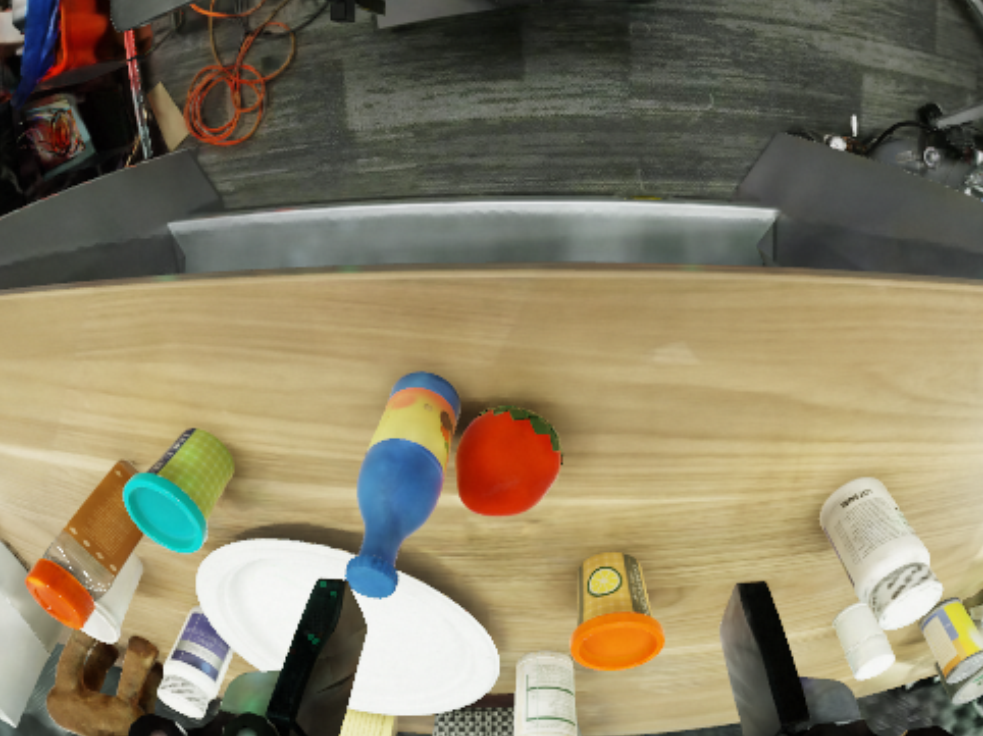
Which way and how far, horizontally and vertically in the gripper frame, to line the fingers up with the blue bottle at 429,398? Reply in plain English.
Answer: Move 5.0 cm left and 2.3 cm down.
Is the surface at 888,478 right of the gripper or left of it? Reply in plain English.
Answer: Easy: right.
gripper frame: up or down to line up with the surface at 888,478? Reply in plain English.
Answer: Move down.
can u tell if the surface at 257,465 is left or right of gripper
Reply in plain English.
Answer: It's left for the surface at 257,465.
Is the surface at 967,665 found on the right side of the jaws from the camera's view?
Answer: yes
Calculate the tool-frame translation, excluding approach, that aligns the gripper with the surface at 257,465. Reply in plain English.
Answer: Move 16.2 cm left and 8.3 cm down.
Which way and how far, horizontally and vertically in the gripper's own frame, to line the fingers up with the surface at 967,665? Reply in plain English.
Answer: Go 34.2 cm right and 27.3 cm down.
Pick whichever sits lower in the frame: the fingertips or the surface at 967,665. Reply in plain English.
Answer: In the frame, the surface at 967,665 appears lower than the fingertips.
